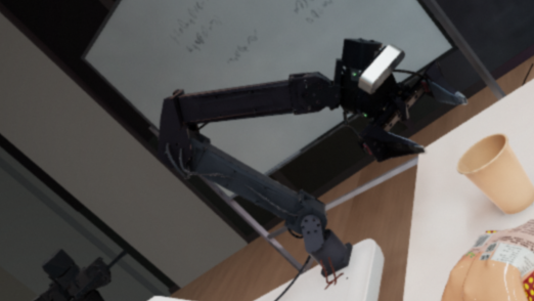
[request] What's the end-to-end length of the paper cup @ column 503, row 180 (cm)? A rough figure will do. Answer in JSON.
[reply] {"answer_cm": 11}
[request] What's the distance from my viewpoint to the paper cup @ column 503, row 180 (cm)? A rough figure will do. Answer in JSON.
[reply] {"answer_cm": 66}
